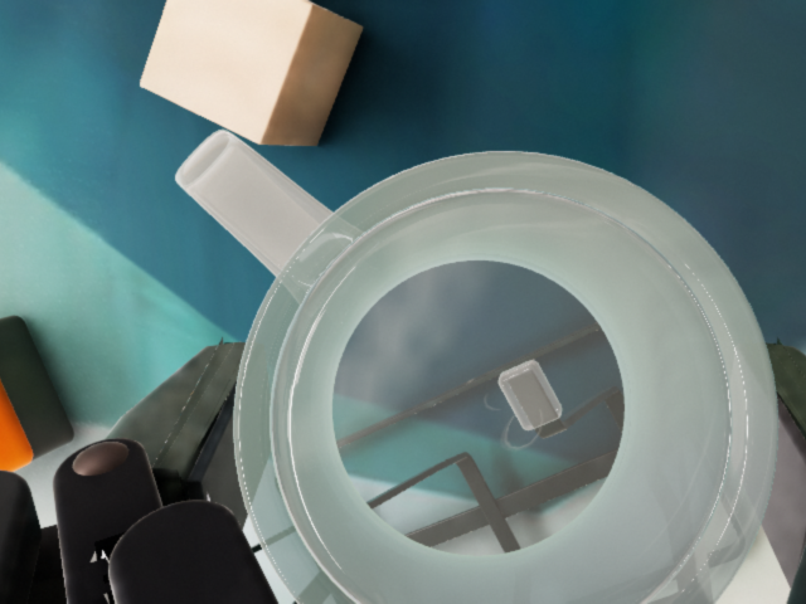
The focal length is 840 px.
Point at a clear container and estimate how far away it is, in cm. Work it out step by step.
Pixel: (486, 363)
Edges: (239, 366), (771, 366)
Apparent size = 771 - 239 = 532 px
Physical size ≈ 6.8 cm
Distance from the camera = focal length × physical size / apparent size = 840 × 6.8 / 532 = 10.7 cm
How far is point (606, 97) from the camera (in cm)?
37.1
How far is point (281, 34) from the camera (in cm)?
33.3
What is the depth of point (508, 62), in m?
0.377
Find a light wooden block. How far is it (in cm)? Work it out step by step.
Pixel: (243, 59)
Edges: (159, 23), (337, 93)
Apparent size = √((337 - 159)² + (93 - 23)²) = 191 px
Physical size ≈ 8.1 cm
Distance from the camera = focal length × physical size / apparent size = 840 × 8.1 / 191 = 35.6 cm
